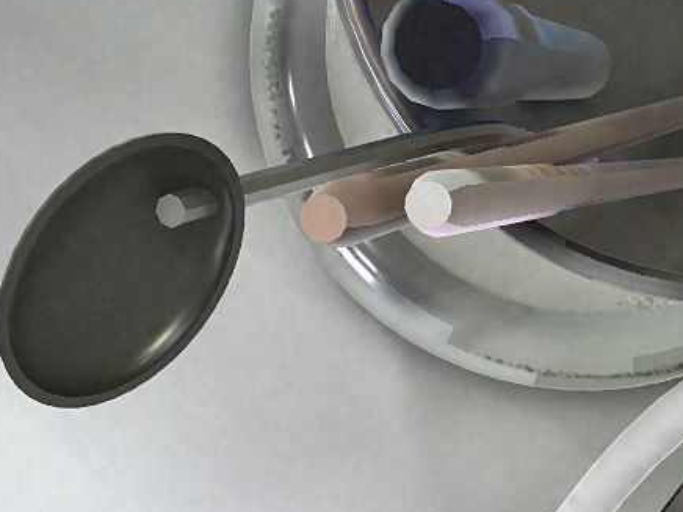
The point at column 486, row 448 sits 44.9 cm from the camera.
When the cylinder located at column 473, row 32 and the thin rod located at column 428, row 204 are compared by distance to the camera, the closer is the thin rod.
When the long spoon located at column 173, row 205 and the point at column 33, row 115 are compared by camera distance, the farther is the point at column 33, row 115.
Going straight from the long spoon located at column 173, row 205 to the thin rod located at column 428, row 204 covers 2.6 cm.
Out of the point at column 221, row 356 and the point at column 475, row 24, the one further from the camera is the point at column 221, row 356.
The point at column 600, row 464 appears at a camera distance of 31.1 cm.
